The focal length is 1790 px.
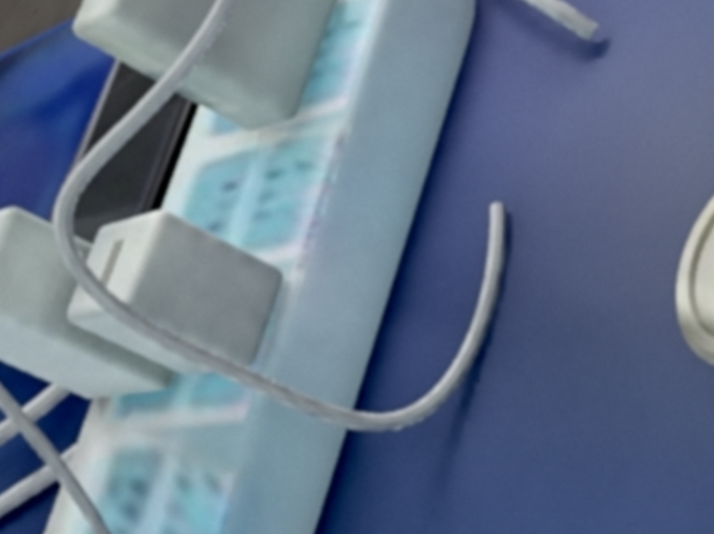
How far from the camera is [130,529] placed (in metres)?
0.452

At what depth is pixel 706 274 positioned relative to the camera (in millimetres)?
310

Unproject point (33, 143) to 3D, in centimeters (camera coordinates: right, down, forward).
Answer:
(-12.8, -4.9, 72.3)

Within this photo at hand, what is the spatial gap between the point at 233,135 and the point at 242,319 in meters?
0.087

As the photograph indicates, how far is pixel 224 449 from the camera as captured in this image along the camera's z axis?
16.95 inches

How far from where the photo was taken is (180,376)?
0.465 meters

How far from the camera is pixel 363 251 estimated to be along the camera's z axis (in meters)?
0.448

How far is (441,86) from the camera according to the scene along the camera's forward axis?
468 mm

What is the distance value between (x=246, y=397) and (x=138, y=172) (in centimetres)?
18.6

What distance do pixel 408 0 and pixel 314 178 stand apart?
55mm

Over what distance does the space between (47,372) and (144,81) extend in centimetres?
17.7

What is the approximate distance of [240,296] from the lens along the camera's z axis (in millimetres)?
430

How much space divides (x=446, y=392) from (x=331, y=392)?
0.144 feet

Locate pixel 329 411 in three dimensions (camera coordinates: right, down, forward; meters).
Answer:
(-0.006, 0.031, 0.392)

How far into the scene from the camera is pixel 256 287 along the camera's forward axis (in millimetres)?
433

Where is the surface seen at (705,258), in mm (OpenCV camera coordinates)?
(61, -1, 312)

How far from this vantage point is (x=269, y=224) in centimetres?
46.1

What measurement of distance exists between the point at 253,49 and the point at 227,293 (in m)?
0.072
